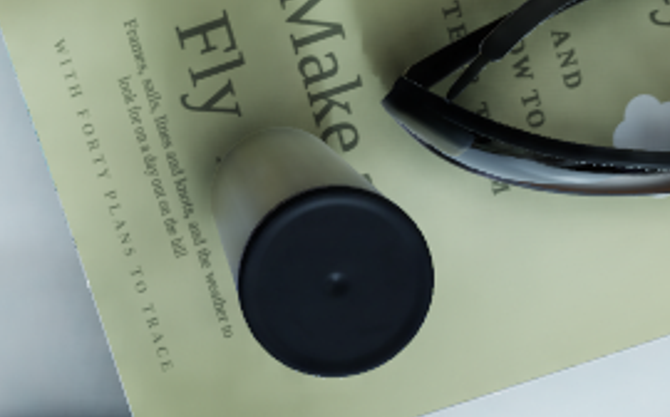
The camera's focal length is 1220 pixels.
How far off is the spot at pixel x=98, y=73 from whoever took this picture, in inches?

10.3

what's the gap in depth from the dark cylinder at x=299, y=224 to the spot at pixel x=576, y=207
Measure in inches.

3.6

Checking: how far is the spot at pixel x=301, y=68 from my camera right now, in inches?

10.6

